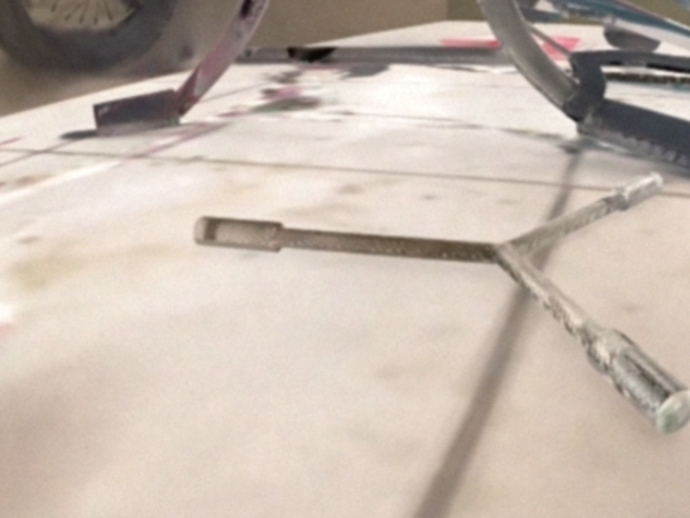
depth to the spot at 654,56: 16.6 inches
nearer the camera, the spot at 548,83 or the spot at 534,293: The spot at 534,293
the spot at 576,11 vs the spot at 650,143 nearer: The spot at 650,143
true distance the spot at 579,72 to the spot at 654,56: 2.3 inches
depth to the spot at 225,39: 21.4 inches
